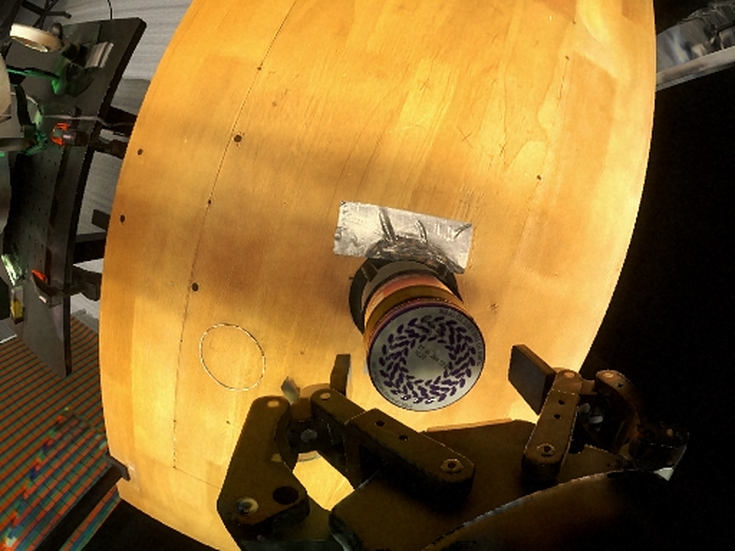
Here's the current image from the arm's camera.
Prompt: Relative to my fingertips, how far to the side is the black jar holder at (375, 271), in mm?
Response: That's 27 millimeters left.

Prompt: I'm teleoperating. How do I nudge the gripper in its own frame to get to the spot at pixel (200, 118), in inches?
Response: Move 8.2 inches left, 7.5 inches up and 5.4 inches forward.

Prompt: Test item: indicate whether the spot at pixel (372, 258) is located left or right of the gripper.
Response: Left, that's it.

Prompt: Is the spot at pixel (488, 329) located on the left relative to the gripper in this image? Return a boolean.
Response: False

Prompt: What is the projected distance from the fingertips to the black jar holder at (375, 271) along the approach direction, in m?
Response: I'd say 0.111 meters.

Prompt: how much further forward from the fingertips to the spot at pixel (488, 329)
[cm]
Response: The spot at pixel (488, 329) is 13.0 centimeters ahead.

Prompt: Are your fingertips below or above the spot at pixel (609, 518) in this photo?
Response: The fingertips appear above the spot at pixel (609, 518) in the photo.

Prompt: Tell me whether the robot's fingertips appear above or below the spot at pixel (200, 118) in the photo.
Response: The robot's fingertips appear below the spot at pixel (200, 118) in the photo.

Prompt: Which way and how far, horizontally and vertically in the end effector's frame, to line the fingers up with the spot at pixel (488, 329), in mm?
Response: To center the spot at pixel (488, 329) on the tool axis, the gripper moves 89 millimeters right and 30 millimeters down.

